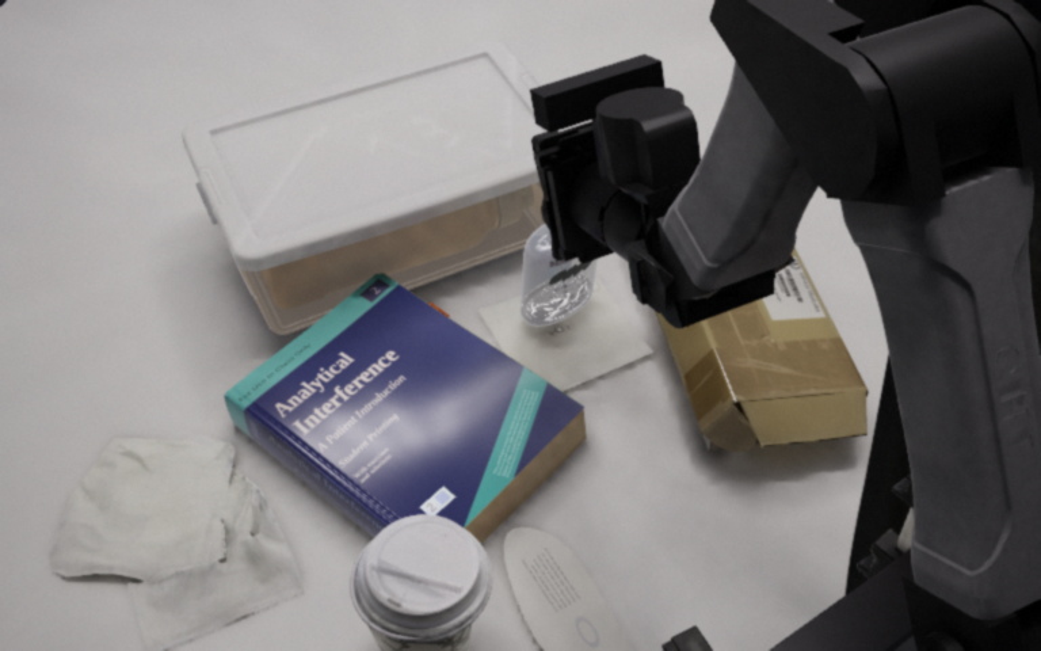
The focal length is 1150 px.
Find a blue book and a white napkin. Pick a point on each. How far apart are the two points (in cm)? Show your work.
Blue book: at (461, 422), depth ≈ 93.9 cm
White napkin: at (148, 488), depth ≈ 94.8 cm
Gap across the image ≈ 26.4 cm
Depth gap = 94.8 - 93.9 = 0.9 cm
Distance = sqrt(gap across the image^2 + depth gap^2) = sqrt(26.4^2 + 0.9^2) = 26.4 cm
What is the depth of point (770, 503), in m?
0.936
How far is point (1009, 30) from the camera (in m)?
0.467
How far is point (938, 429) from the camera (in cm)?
51.1
